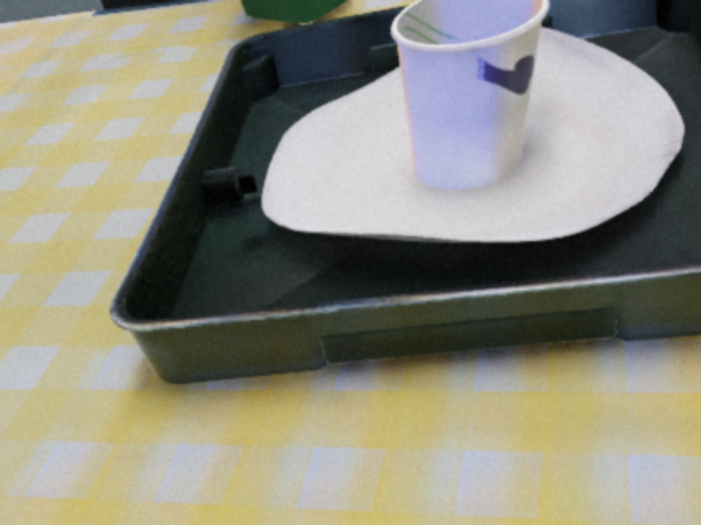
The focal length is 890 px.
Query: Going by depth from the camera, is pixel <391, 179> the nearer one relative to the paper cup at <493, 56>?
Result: Nope
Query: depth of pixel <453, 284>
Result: 37.7 centimeters
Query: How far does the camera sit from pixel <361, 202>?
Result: 43.7 centimeters
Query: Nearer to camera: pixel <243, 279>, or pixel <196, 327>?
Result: Pixel <196, 327>
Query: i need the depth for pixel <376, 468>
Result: 30.9 centimeters
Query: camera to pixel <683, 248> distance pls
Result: 36.3 centimeters
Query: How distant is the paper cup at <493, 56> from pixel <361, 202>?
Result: 9.7 centimeters
